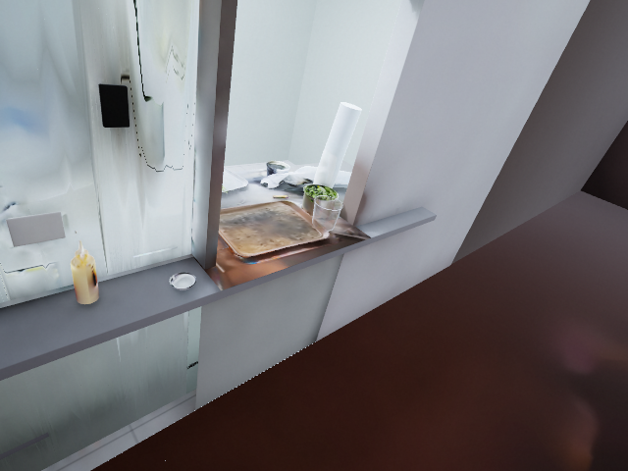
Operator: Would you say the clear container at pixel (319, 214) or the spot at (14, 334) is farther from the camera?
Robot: the clear container at pixel (319, 214)
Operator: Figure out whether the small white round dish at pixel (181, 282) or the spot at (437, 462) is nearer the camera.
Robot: the small white round dish at pixel (181, 282)
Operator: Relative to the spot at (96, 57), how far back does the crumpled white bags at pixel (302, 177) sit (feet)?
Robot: 3.4 ft
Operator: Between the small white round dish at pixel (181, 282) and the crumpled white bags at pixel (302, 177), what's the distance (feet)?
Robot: 3.0 ft
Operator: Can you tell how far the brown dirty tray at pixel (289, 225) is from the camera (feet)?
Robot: 5.1 ft
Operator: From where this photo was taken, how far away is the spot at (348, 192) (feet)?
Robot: 5.4 ft
